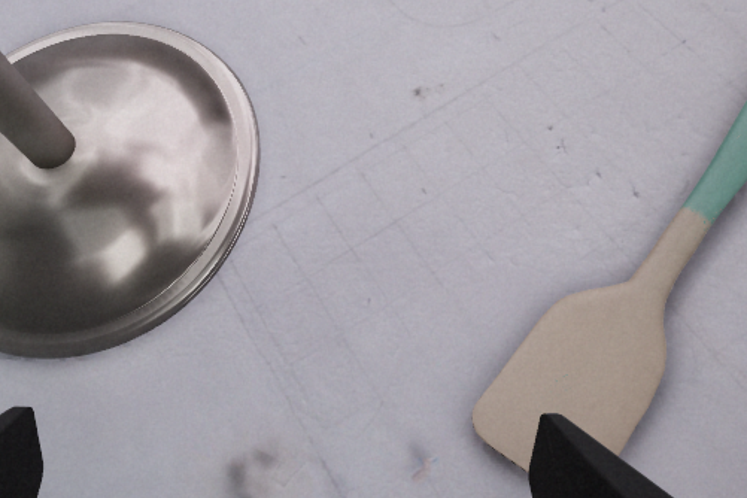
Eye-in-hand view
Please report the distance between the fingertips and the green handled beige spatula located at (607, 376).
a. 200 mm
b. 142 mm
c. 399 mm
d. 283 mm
b

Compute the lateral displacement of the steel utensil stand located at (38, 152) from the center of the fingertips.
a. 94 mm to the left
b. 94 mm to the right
a

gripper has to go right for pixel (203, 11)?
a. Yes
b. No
b

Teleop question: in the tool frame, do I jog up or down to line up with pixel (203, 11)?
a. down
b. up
b

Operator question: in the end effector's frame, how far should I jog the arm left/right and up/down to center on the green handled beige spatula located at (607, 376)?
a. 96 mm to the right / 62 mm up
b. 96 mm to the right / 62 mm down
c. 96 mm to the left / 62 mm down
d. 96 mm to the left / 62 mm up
b

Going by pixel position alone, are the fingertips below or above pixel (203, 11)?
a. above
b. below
b

